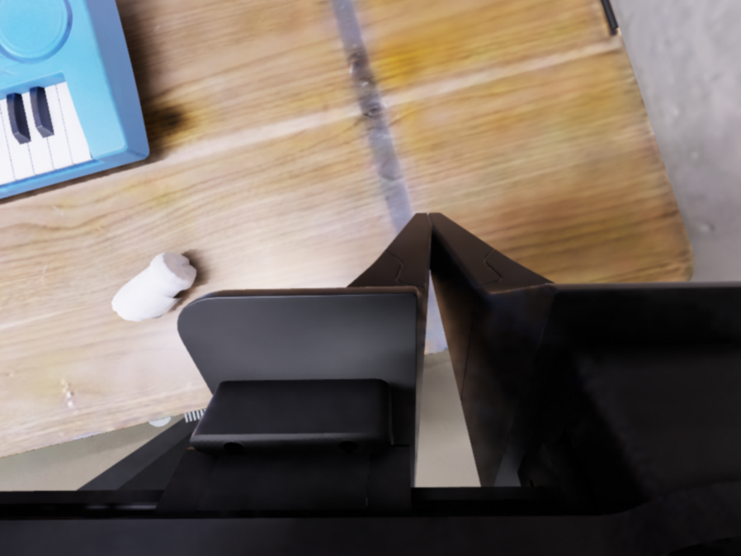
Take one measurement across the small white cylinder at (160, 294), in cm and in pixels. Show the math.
Real size ≈ 3.6 cm
Opposite edges: (140, 272), (171, 307)
Size in pixels = √((171 − 140)² + (307 − 272)²) = 47 px
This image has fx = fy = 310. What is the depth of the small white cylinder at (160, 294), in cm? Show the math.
Depth = focal length × real size / size in pixels = 310 × 3.6 / 47 = 23.7 cm
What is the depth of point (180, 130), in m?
0.284
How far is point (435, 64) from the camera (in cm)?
27.8
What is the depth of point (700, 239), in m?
0.249
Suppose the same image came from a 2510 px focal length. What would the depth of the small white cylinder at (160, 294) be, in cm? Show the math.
Depth = focal length × real size / size in pixels = 2510 × 3.6 / 47 = 192.3 cm
